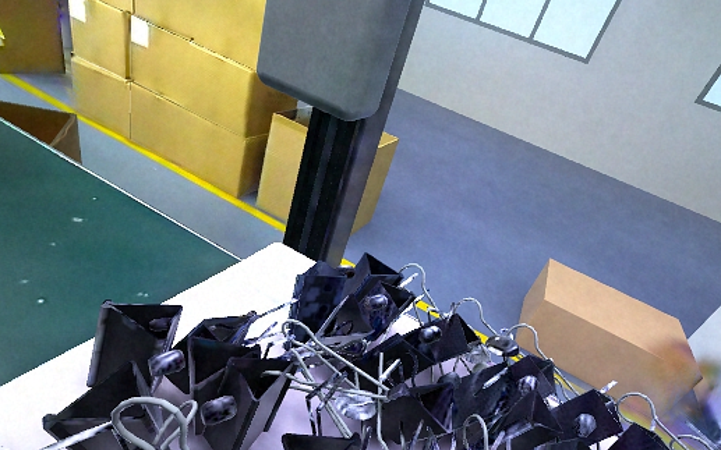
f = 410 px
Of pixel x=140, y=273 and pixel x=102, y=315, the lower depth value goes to pixel x=102, y=315.
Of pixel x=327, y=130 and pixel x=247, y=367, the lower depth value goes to pixel x=247, y=367.
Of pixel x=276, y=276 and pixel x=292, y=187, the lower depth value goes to pixel x=276, y=276.
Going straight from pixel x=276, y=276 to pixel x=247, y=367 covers 13.7 centimeters.
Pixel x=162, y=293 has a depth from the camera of 29.5 centimeters.
